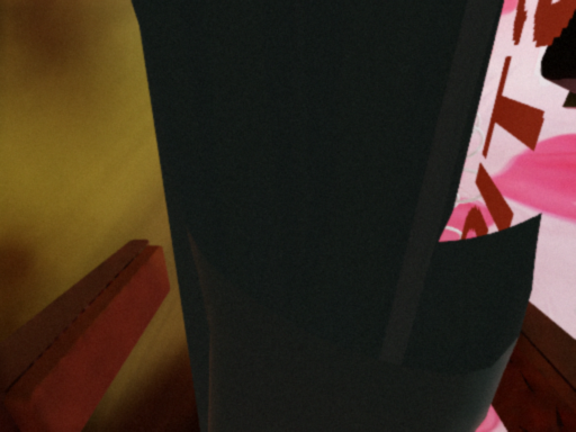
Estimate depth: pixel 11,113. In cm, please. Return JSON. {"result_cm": 7}
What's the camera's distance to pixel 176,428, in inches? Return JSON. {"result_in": 5}
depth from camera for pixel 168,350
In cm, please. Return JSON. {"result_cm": 13}
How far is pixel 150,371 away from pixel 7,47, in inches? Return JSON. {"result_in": 5}
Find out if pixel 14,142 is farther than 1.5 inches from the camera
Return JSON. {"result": true}
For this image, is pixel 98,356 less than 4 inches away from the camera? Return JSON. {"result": true}
